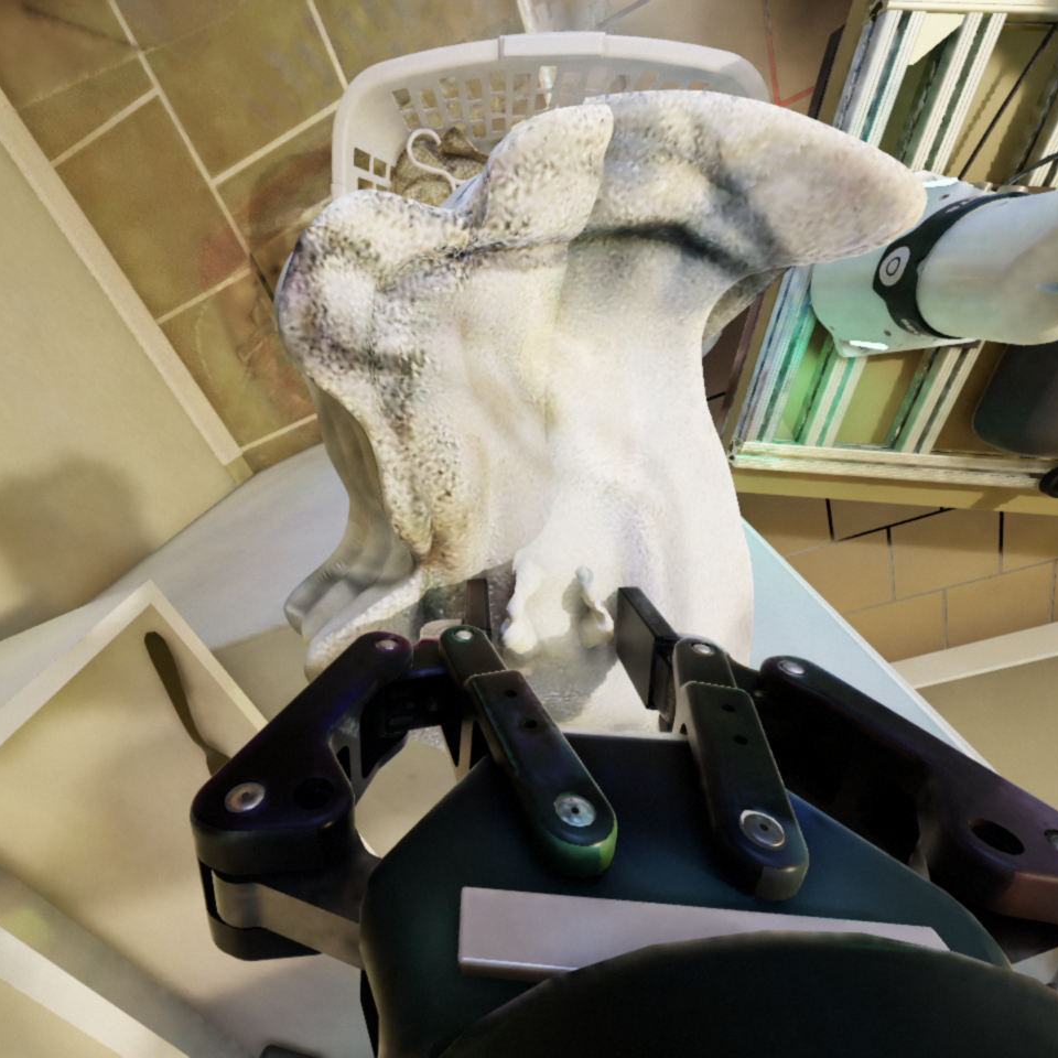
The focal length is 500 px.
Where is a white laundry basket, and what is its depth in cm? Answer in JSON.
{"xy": [382, 138], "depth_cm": 78.1}
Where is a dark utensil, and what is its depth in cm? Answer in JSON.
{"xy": [169, 679], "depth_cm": 37.8}
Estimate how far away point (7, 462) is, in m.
0.694
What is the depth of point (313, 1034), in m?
0.654
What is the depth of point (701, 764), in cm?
8.4
